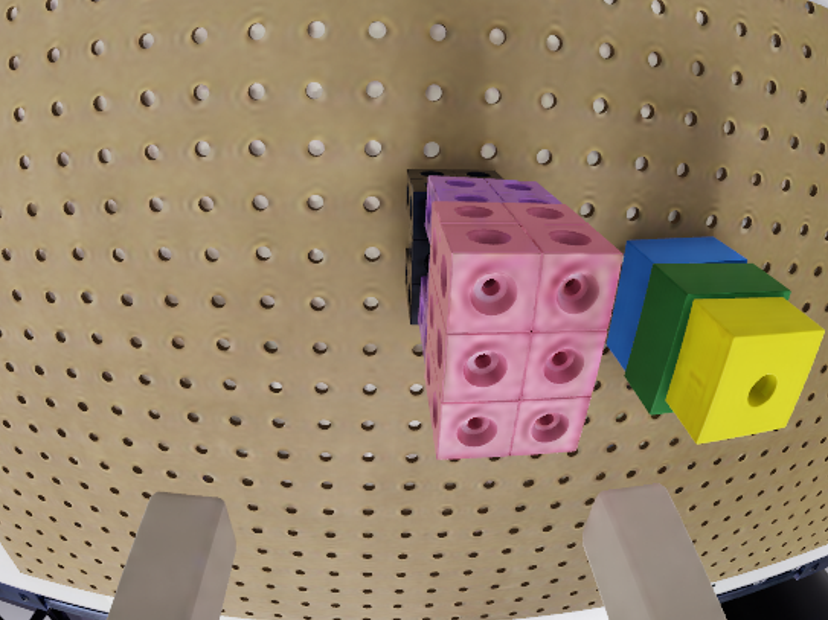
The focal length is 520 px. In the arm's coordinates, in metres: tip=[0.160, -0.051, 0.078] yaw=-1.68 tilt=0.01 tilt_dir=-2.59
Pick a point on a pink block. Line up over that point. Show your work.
Pink block: at (546, 322)
Where the gripper would land: (392, 257)
Error right in the image ≈ 0.033 m
Error up in the image ≈ 0.033 m, after correcting for the viewing angle (in raw pixels, the point is below the landing spot)
Image right, in the arm's axes = (cos(yaw), sin(yaw)) = (cos(-1.68), sin(-1.68)) = (-0.109, -0.994)
Image up, in the arm's axes = (-sin(yaw), cos(yaw)) = (0.994, -0.109)
Move = error right × image right + error up × image up = 0.033 × (-0.109, -0.994) + 0.033 × (0.994, -0.109) = (0.029, -0.036) m
Goal = tip + move = (0.160, -0.051) + (0.029, -0.036) = (0.189, -0.087) m
Distance to move = √(0.029² + (-0.036)²) = 0.046 m
Lined up to begin with (within 0.02 m)? 0.046 ≥ 0.02, so no
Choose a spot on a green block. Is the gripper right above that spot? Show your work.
Green block: at (665, 279)
Where the gripper would land: (392, 257)
Error right in the image ≈ 0.114 m
Error up in the image ≈ 0.010 m, after correcting for the viewing angle (in raw pixels, the point is below the landing spot)
Image right, in the arm's axes = (cos(yaw), sin(yaw)) = (cos(-1.68), sin(-1.68)) = (-0.109, -0.994)
Image up, in the arm's axes = (-sin(yaw), cos(yaw)) = (0.994, -0.109)
Move = error right × image right + error up × image up = 0.114 × (-0.109, -0.994) + 0.010 × (0.994, -0.109) = (-0.002, -0.114) m
Goal = tip + move = (0.160, -0.051) + (-0.002, -0.114) = (0.158, -0.165) m
Distance to move = √((-0.002)² + (-0.114)²) = 0.114 m
Lined up (within 0.02 m)? 0.114 ≥ 0.02, so no
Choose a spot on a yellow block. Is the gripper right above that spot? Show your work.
Yellow block: at (725, 367)
Where the gripper would land: (392, 257)
Error right in the image ≈ 0.117 m
Error up in the image ≈ -0.002 m
Image right, in the arm's axes = (cos(yaw), sin(yaw)) = (cos(-1.68), sin(-1.68)) = (-0.109, -0.994)
Image up, in the arm's axes = (-sin(yaw), cos(yaw)) = (0.994, -0.109)
Move = error right × image right + error up × image up = 0.117 × (-0.109, -0.994) + (-0.002) × (0.994, -0.109) = (-0.015, -0.116) m
Goal = tip + move = (0.160, -0.051) + (-0.015, -0.116) = (0.145, -0.167) m
Distance to move = √((-0.015)² + (-0.116)²) = 0.117 m
Lined up (within 0.02 m)? 0.117 ≥ 0.02, so no
